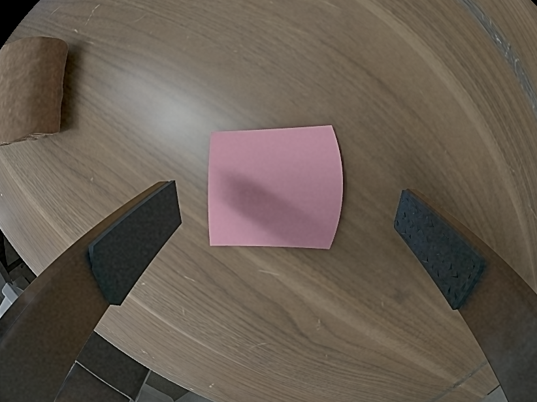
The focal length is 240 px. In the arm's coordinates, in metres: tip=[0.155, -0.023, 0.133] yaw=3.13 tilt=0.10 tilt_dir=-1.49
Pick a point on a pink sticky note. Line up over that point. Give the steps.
Pink sticky note: at (273, 173)
Spot straight below the gripper: (288, 184)
Gap right in the image: about -0.008 m
Gap up in the image: about 0.006 m
Image right, in the arm's axes = (cos(yaw), sin(yaw)) = (cos(3.13), sin(3.13)) = (-1.000, 0.012)
Image up, in the arm's axes = (-sin(yaw), cos(yaw)) = (-0.012, -1.000)
Move = gap right * image right + gap up * image up = -0.008 * (-1.000, 0.012) + 0.006 * (-0.012, -1.000) = (0.008, -0.006) m
New position = tip + move = (0.155, -0.023) + (0.008, -0.006) = (0.163, -0.029) m
Distance to move = sqrt(0.008^2 + (-0.006)^2) = 0.010 m
Already lined up (within 0.02 m)? 0.010 < 0.02, so yes
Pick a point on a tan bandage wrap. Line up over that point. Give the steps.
Tan bandage wrap: at (51, 111)
Spot straight below the gripper: (288, 184)
Gap right in the image: about -0.167 m
Gap up in the image: about 0.064 m
Image right, in the arm's axes = (cos(yaw), sin(yaw)) = (cos(3.13), sin(3.13)) = (-1.000, 0.012)
Image up, in the arm's axes = (-sin(yaw), cos(yaw)) = (-0.012, -1.000)
Move = gap right * image right + gap up * image up = -0.167 * (-1.000, 0.012) + 0.064 * (-0.012, -1.000) = (0.166, -0.066) m
New position = tip + move = (0.155, -0.023) + (0.166, -0.066) = (0.321, -0.089) m
Distance to move = sqrt(0.166^2 + (-0.066)^2) = 0.179 m
Already lined up (within 0.02 m)? 0.179 >= 0.02, so no
